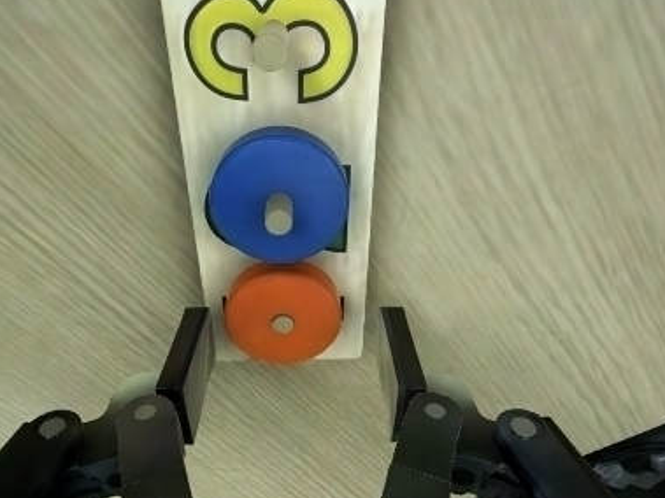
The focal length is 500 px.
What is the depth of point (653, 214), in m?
0.165
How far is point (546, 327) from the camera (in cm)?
19.0
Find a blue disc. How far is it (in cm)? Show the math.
Pixel: (244, 176)
Edge pixels: (209, 194), (349, 194)
Apparent span = 349 - 209 = 140 px
Actual span ≈ 3.7 cm
Depth = focal length · actual span / apparent span = 500 · 3.7 / 140 = 13.2 cm
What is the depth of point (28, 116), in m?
0.143
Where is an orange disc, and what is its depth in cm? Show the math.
Pixel: (253, 321)
Edge pixels: (224, 312), (342, 312)
Apparent span = 342 - 224 = 118 px
Actual span ≈ 3.6 cm
Depth = focal length · actual span / apparent span = 500 · 3.6 / 118 = 15.3 cm
